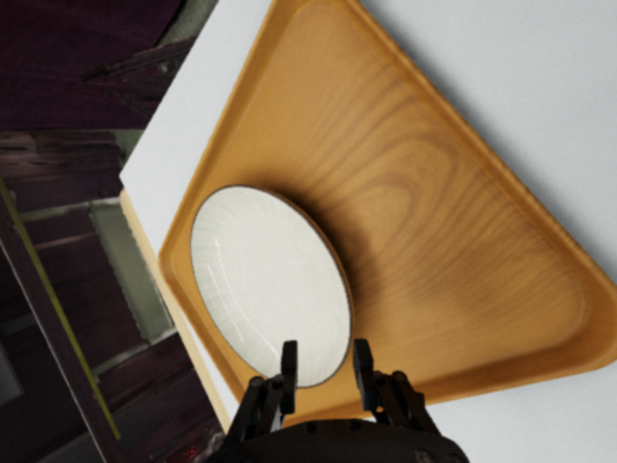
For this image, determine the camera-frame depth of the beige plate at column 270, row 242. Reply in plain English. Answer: The camera is 9.5 inches from the beige plate at column 270, row 242.
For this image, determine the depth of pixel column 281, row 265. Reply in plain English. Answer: The camera is 9.5 inches from pixel column 281, row 265.
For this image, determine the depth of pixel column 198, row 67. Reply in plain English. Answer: The camera is 10.0 inches from pixel column 198, row 67.
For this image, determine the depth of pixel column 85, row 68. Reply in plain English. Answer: The camera is 48.8 inches from pixel column 85, row 68.
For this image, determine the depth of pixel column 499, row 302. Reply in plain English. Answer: The camera is 5.8 inches from pixel column 499, row 302.
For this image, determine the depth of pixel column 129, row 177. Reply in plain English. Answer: The camera is 16.0 inches from pixel column 129, row 177.
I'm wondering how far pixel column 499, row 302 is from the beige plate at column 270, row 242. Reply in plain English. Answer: Roughly 6.7 inches in a straight line.
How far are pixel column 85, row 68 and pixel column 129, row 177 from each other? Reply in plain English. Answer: Looks like 48.7 inches.
